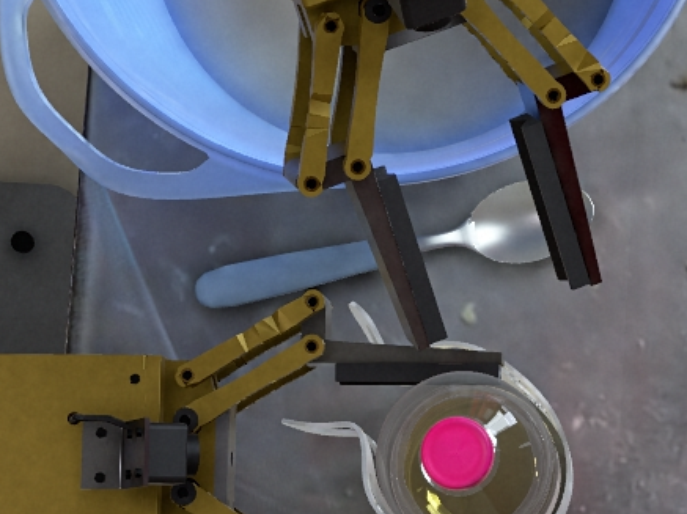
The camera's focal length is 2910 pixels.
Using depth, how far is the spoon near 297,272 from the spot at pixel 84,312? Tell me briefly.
It's about 11 cm.
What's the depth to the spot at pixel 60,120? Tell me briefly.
The spot at pixel 60,120 sits about 125 cm away.
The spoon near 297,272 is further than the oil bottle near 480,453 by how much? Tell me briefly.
The gap is 27 cm.
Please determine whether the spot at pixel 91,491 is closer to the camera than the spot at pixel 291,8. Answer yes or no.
yes
